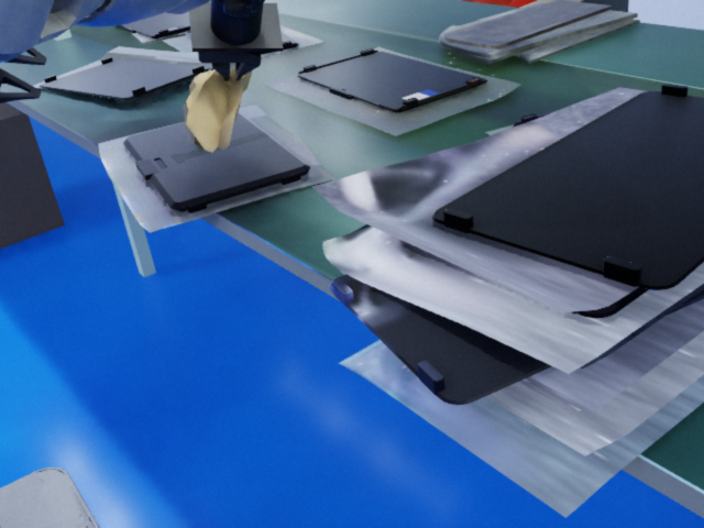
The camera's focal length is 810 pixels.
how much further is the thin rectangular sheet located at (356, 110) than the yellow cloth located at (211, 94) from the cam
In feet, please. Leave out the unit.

1.2

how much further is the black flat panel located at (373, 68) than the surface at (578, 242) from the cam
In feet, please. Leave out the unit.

3.1

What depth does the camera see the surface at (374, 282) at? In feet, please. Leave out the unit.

2.0

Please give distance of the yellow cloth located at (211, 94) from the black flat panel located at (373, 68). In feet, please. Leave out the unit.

2.0

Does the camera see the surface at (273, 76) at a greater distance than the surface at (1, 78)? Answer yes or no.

Yes.

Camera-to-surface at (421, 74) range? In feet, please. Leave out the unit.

4.8

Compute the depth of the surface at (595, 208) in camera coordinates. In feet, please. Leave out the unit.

2.0

